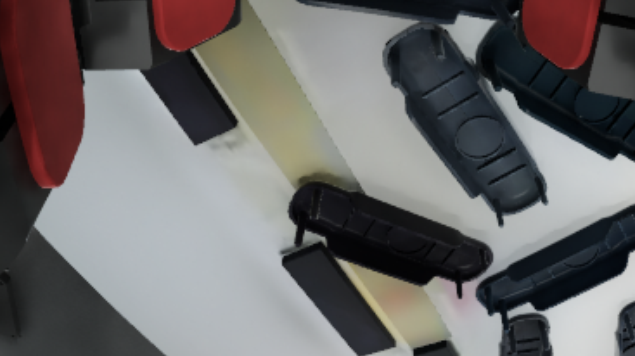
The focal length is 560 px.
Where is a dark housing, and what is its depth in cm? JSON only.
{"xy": [511, 185], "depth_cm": 21.1}
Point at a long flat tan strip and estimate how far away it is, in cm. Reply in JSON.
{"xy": [260, 106], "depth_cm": 20.3}
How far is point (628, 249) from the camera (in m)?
0.220
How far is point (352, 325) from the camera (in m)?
0.262
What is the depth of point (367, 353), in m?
0.275
